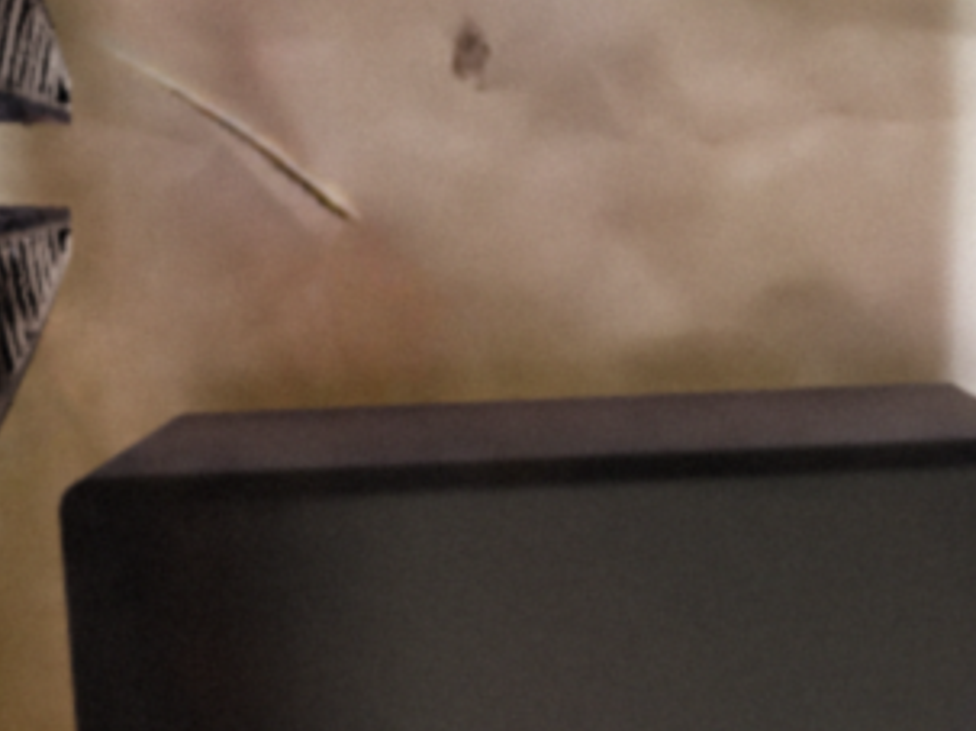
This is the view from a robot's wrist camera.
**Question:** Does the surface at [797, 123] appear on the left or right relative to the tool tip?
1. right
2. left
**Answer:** 1.

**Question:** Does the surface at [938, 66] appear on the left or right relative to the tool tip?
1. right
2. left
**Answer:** 1.

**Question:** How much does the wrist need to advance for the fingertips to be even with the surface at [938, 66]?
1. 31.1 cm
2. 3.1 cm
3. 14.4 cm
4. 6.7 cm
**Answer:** 2.

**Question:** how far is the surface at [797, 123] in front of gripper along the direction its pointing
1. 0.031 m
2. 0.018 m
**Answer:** 1.

